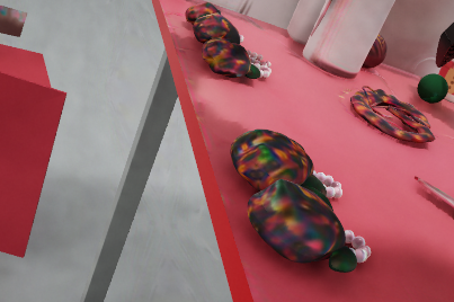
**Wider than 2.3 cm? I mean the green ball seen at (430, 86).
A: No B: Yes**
B

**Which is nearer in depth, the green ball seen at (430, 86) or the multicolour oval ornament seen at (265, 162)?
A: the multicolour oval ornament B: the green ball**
A

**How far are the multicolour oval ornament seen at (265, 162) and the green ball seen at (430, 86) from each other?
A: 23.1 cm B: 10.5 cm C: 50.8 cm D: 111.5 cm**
C

